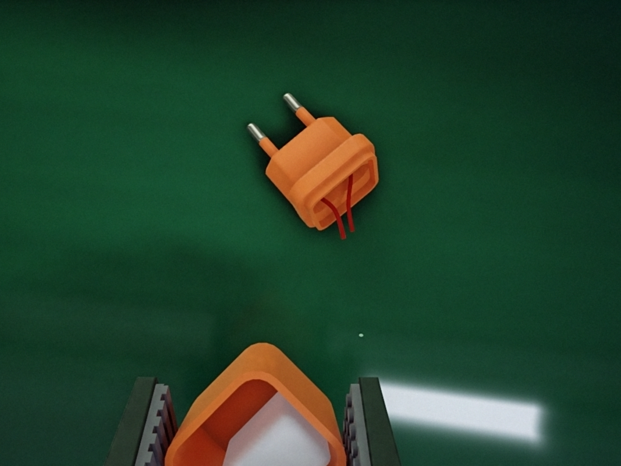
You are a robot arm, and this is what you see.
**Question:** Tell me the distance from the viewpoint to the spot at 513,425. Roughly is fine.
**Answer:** approximately 19 cm

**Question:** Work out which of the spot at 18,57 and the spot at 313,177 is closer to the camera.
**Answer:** the spot at 313,177

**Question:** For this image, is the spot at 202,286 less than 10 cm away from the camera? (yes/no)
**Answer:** no

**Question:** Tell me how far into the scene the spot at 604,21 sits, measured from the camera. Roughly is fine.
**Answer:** approximately 20 cm

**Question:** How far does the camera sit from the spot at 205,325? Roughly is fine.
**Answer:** approximately 19 cm

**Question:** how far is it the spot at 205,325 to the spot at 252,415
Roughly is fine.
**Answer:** approximately 6 cm

